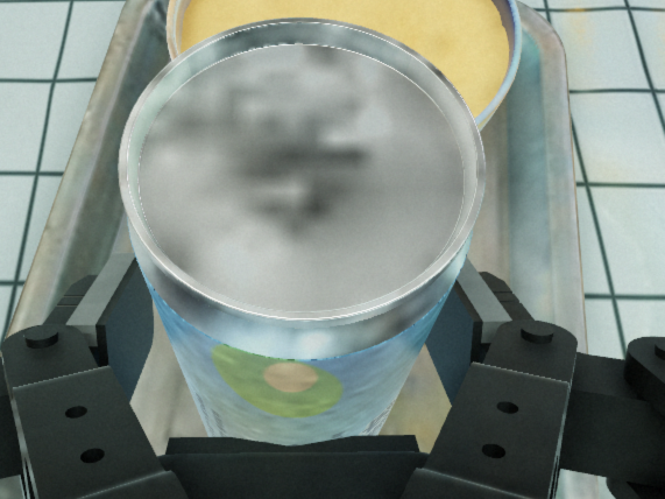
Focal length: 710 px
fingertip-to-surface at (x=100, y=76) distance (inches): 6.2
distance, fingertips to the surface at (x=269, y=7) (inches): 5.4
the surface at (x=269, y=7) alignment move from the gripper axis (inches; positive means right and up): -0.2, 2.2
